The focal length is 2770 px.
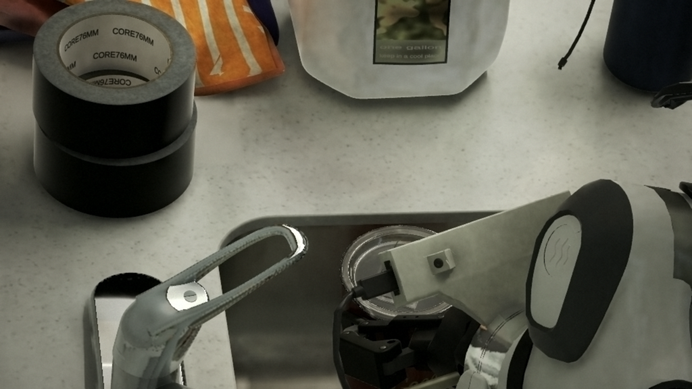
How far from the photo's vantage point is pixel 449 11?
1976 mm

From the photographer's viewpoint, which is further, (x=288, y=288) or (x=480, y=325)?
(x=288, y=288)

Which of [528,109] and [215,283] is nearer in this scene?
[215,283]

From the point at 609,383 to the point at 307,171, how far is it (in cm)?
43.0

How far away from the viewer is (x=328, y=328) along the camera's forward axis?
6.672ft

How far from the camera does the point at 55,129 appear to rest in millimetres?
1891

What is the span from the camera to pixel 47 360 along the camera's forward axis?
1.819 m

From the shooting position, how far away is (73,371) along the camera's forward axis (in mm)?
1814

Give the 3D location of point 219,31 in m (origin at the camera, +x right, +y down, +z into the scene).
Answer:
(-0.093, -0.120, 2.040)

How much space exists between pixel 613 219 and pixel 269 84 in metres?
0.481

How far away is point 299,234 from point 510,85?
0.399 metres

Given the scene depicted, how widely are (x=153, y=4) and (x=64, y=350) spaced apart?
31.2 cm

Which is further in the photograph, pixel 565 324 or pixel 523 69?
pixel 523 69

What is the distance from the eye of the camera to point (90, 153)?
74.39 inches

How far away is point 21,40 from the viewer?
2050mm

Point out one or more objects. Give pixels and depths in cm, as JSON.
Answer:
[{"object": "faucet", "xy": [150, 340], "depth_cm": 171.3}, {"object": "black cylinder", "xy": [103, 175], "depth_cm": 189.5}]

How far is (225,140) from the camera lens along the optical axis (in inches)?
78.50

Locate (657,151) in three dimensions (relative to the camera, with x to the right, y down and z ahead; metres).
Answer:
(0.229, -0.031, 2.033)
